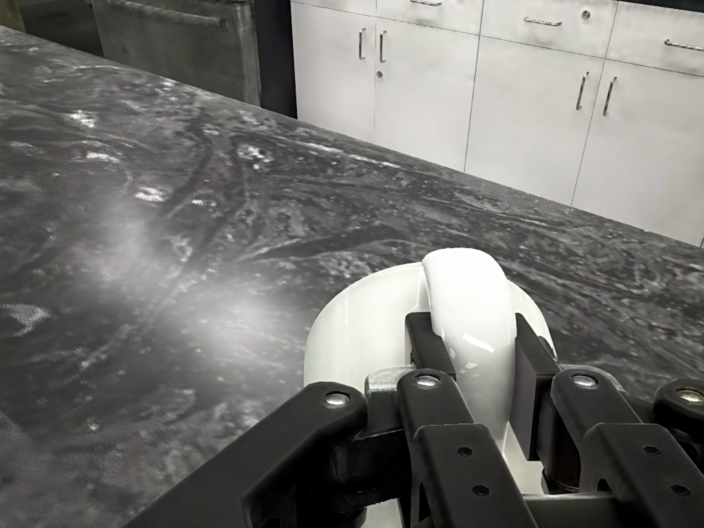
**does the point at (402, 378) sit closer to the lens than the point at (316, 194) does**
Yes.

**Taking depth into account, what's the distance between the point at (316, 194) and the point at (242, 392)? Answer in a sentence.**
From the point at (316, 194) to the point at (242, 392) it is 0.21 m.

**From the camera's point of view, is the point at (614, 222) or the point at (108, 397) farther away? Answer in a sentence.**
Comparing how far the point at (108, 397) and the point at (614, 222) are from the camera, the farther is the point at (614, 222).

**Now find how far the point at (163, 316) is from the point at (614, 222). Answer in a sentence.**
The actual distance between the point at (614, 222) and the point at (163, 316) is close to 0.32 m.

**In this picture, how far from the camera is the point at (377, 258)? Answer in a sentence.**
The photo places the point at (377, 258) at a depth of 0.42 m.

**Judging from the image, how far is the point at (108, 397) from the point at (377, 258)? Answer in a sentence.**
Measured point to point, the point at (108, 397) and the point at (377, 258) are 0.19 m apart.

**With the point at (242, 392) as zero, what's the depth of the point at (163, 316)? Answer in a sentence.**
Seen from the camera, the point at (163, 316) lies further off than the point at (242, 392) by about 0.05 m.

